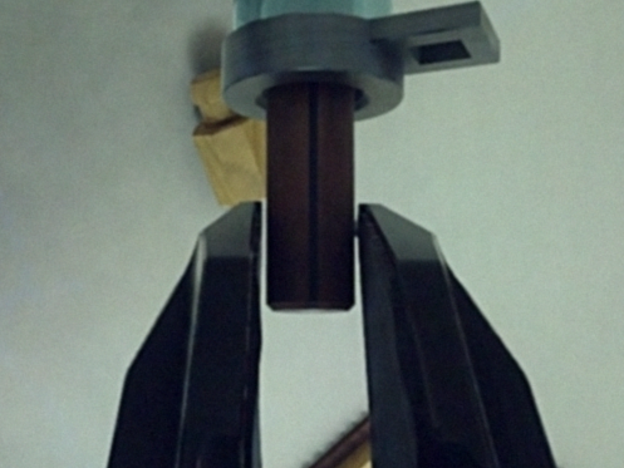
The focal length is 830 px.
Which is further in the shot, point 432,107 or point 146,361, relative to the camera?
point 432,107

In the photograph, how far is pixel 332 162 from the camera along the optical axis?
11.7 centimetres

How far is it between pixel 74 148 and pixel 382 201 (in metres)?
0.093

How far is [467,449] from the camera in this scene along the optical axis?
0.244 feet

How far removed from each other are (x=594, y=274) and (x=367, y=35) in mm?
175

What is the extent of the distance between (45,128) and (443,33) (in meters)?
0.161

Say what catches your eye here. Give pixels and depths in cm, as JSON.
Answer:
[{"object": "dark brown cylinder", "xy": [291, 274], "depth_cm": 11.4}]

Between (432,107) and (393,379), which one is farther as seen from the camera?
(432,107)

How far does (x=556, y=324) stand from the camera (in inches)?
10.69

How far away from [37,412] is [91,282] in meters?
0.055

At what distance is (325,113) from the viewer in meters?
0.117

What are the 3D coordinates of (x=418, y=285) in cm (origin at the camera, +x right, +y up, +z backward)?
(1.1, -0.6, -9.1)

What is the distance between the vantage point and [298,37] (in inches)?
4.42

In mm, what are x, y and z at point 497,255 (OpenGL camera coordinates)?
(57, -7, -261)

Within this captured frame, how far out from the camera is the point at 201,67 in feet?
0.774

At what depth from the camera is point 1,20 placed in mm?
229

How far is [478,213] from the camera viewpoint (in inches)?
10.08
